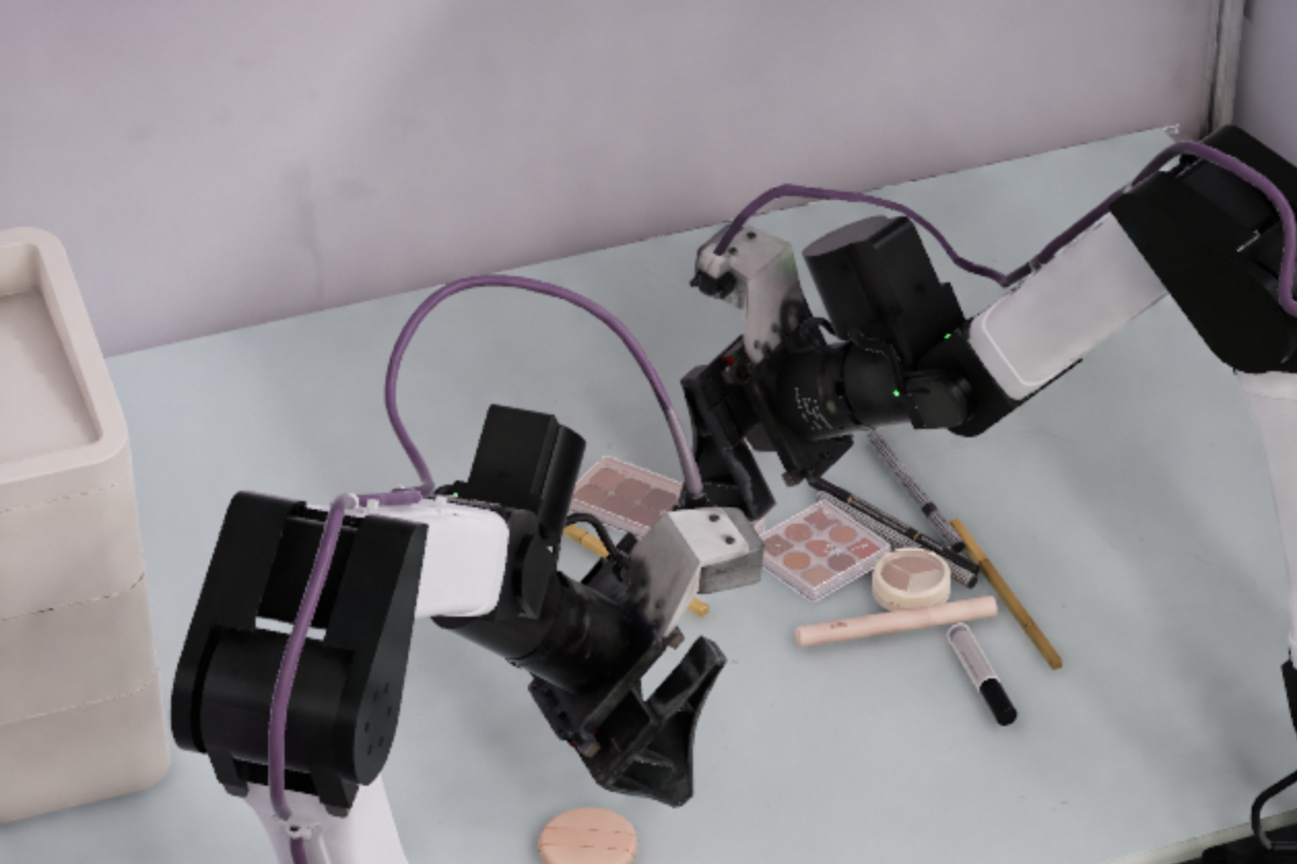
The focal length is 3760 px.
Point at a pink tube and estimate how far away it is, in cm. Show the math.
Location: (898, 617)
Opposite edges: (796, 637), (927, 616)
Span in the image = sqrt((927 - 796)^2 + (637 - 616)^2) = 133 px
True span: about 8.6 cm
Depth = focal length * true span / span in the image = 3760 * 8.6 / 133 = 243.1 cm
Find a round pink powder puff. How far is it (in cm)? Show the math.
Location: (570, 846)
Opposite edges: (538, 845), (637, 845)
Span in the image = 637 - 538 = 99 px
True span: about 5.8 cm
Depth = focal length * true span / span in the image = 3760 * 5.8 / 99 = 220.3 cm
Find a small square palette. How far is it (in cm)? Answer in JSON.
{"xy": [823, 553], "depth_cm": 241.9}
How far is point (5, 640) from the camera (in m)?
2.148
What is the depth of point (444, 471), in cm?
250.0
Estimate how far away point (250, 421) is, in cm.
253.9
